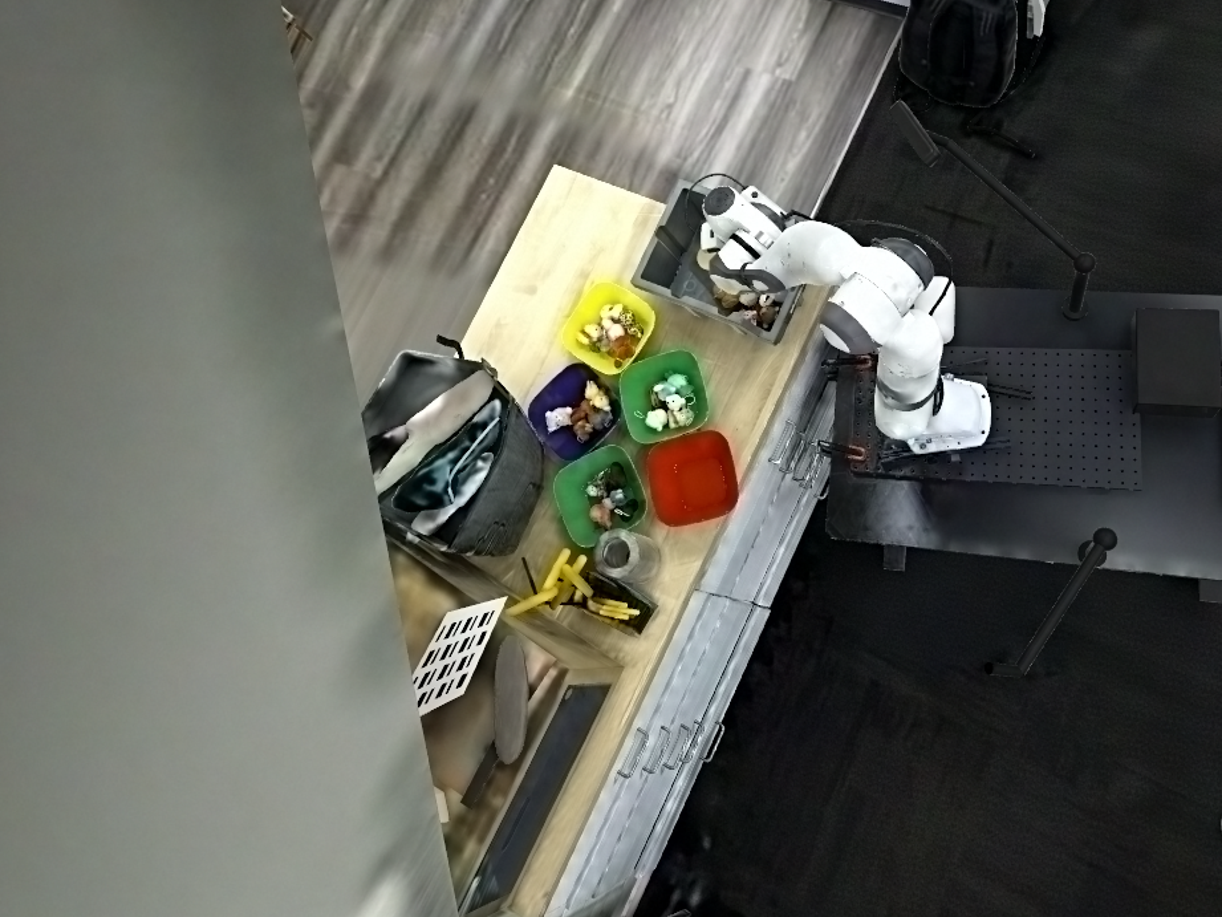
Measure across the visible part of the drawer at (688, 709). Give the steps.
Real size ≈ 75.9 cm
Opposite edges: (607, 890), (738, 601)
Size in pixels = √((738 - 607)² + (890 - 601)²) = 317 px
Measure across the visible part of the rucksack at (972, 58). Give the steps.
Real size ≈ 41.6 cm
Opposite edges: (899, 50), (1033, 66)
Size in pixels = √((1033 - 899)² + (66 - 50)²) = 135 px
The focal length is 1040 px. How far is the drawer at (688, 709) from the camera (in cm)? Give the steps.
Depth = focal length × real size / size in pixels = 1040 × 75.9 / 317 = 249.0 cm
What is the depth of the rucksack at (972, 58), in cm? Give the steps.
Depth = focal length × real size / size in pixels = 1040 × 41.6 / 135 = 320.5 cm
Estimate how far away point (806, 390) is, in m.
2.529
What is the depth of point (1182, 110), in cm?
319.5
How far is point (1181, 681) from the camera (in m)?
2.738
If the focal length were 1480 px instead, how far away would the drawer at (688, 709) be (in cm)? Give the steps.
Depth = focal length × real size / size in pixels = 1480 × 75.9 / 317 = 354.4 cm
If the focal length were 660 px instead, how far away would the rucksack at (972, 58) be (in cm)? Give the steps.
Depth = focal length × real size / size in pixels = 660 × 41.6 / 135 = 203.4 cm
